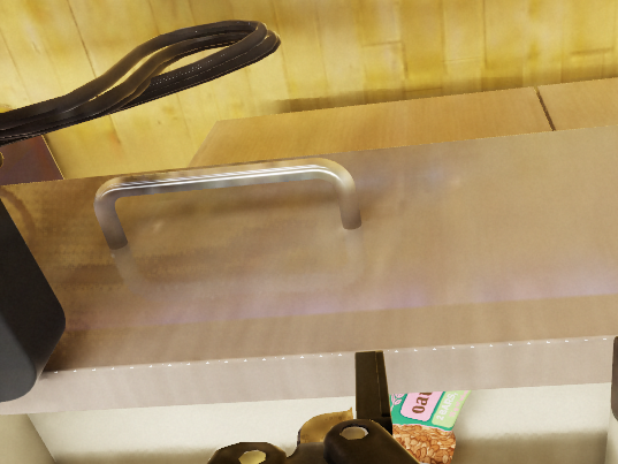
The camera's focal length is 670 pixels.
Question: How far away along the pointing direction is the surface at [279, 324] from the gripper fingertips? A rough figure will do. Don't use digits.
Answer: Five centimetres.

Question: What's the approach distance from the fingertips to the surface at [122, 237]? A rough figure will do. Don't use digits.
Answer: Twelve centimetres.

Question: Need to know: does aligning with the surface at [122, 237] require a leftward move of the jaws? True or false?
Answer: True.

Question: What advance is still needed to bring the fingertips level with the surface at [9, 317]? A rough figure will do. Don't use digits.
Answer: Two centimetres.

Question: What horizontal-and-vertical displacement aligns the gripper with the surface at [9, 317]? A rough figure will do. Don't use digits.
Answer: Left: thirteen centimetres; up: one centimetre.

